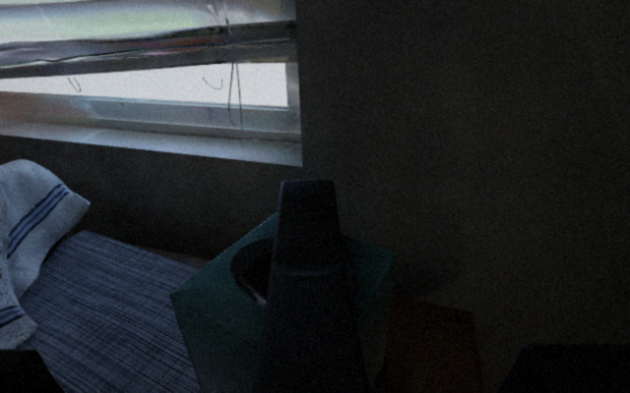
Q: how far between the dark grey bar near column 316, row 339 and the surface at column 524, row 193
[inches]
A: About 12.2 in.
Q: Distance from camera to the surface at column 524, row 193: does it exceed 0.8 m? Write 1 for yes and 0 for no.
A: 0
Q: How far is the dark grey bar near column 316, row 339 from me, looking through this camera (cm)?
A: About 14.3 cm.
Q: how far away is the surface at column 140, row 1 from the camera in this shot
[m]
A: About 0.400 m.
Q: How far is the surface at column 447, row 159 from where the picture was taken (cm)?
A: About 35.3 cm.
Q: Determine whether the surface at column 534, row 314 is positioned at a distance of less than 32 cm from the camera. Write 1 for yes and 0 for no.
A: 0
